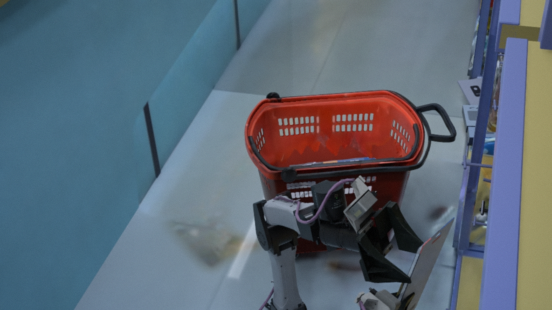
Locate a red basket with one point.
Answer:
(284, 155)

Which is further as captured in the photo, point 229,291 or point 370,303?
point 229,291

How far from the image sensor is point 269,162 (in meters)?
2.253

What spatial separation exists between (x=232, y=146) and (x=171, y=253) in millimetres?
572

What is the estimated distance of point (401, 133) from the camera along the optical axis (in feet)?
7.142

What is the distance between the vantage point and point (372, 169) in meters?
1.917

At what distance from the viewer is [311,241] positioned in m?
2.141

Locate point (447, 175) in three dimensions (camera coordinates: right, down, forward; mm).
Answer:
(578, 70, 2500)

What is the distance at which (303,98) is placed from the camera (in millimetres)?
2198

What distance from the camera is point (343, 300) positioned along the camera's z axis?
207.3 centimetres

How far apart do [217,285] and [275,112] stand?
0.536 metres

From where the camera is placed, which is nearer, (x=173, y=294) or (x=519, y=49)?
(x=519, y=49)

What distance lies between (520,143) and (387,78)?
2.531 metres

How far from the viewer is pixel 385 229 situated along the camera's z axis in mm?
1398

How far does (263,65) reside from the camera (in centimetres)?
314.6

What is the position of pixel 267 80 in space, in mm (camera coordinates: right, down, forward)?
(-37, -305, 3046)

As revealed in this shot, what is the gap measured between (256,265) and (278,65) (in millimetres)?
1182

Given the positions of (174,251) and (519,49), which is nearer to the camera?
(519,49)
